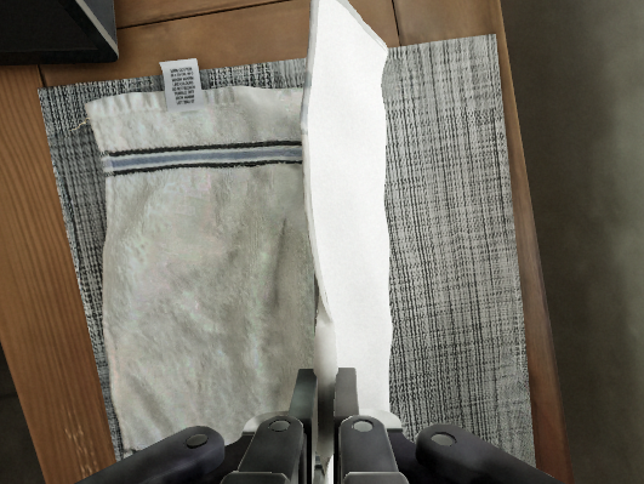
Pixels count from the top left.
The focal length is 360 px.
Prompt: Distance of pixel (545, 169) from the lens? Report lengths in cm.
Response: 37.1 cm

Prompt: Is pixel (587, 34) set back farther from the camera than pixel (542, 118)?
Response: Nope

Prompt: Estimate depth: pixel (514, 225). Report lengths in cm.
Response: 27.3 cm

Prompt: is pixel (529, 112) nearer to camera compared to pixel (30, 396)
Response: Nope

